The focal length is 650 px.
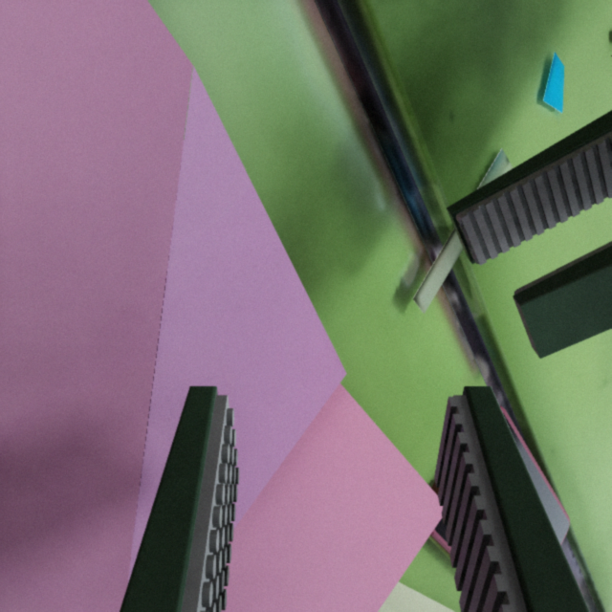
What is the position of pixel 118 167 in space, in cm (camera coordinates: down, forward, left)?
(-2.9, 13.6, 3.9)

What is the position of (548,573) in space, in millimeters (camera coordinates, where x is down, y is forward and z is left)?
(35, 85, -32)

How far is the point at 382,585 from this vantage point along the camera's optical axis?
238 mm

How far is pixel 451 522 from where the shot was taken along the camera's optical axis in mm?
111

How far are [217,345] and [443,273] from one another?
5.13 inches

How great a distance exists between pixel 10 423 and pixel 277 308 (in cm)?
6.9

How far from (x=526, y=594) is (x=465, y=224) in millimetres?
142

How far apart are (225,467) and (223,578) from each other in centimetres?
1.7

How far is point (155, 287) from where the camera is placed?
0.142 meters

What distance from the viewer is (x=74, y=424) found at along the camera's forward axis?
14.4cm

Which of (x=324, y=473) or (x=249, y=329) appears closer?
(x=249, y=329)

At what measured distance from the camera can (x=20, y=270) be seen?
135 millimetres

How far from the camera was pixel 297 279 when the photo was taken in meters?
0.176

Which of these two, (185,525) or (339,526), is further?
(339,526)

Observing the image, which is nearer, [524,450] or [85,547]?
[85,547]

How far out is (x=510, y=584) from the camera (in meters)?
0.085

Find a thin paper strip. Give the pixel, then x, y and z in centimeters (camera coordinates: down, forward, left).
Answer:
[426,295], at (-0.4, 25.9, -4.8)

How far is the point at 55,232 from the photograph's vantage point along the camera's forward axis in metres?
0.135

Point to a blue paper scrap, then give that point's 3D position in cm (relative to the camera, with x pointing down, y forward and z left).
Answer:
(556, 99), at (-9.0, 28.4, -10.9)
